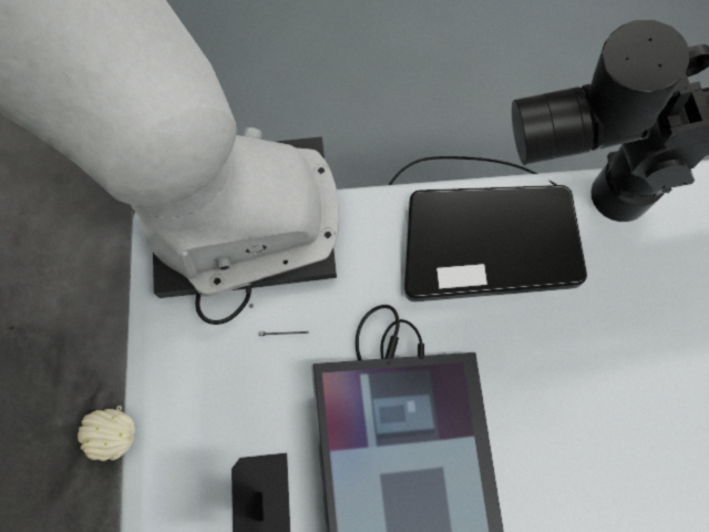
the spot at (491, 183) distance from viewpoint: 81.0 centimetres
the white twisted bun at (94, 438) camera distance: 71.6 centimetres
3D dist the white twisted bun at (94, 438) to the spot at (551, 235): 53.1 centimetres
